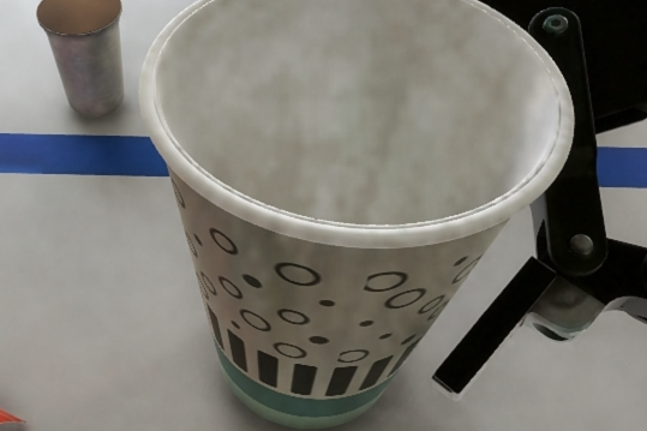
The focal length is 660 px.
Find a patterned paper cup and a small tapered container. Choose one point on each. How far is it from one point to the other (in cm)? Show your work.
Patterned paper cup: at (345, 135), depth: about 18.9 cm
Small tapered container: at (83, 22), depth: about 25.9 cm
Offset in the image plane: about 10.7 cm
Depth offset = 25.9 - 18.9 = 7.0 cm
Straight-line distance = sqrt(offset in the image plane^2 + depth offset^2) = sqrt(10.7^2 + 7.0^2) = 12.8 cm
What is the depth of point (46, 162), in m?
0.277
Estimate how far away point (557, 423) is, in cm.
20.9
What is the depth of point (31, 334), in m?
0.228
